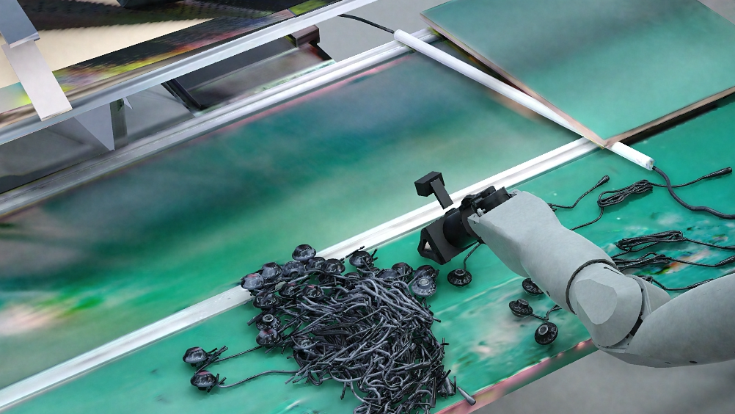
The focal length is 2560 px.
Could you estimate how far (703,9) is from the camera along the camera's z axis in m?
4.76

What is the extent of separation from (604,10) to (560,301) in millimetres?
1112

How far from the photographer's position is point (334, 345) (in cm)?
400.9

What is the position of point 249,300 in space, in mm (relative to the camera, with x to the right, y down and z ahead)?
(-191, 151, 4126)

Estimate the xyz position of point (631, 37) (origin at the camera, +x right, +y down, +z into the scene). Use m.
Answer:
(0.483, -0.309, 4.689)

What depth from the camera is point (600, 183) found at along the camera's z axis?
4.38 m

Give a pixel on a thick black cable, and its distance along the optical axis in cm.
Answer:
(678,198), 434.4 cm

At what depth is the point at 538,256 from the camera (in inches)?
150.94

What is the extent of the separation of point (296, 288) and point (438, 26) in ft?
2.65

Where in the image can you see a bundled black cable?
(653,238)

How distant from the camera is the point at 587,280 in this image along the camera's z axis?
370.6 cm

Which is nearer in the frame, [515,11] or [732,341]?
[732,341]

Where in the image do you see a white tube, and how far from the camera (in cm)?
(487, 78), 461.1 cm

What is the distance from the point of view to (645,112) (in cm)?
449.0

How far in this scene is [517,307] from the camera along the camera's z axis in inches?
161.15

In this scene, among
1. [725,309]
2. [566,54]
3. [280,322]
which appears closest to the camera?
[725,309]

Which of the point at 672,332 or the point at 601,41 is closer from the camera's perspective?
the point at 672,332

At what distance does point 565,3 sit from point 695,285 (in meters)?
0.82

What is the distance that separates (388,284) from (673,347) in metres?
0.67

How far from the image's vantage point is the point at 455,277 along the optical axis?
416.6 cm
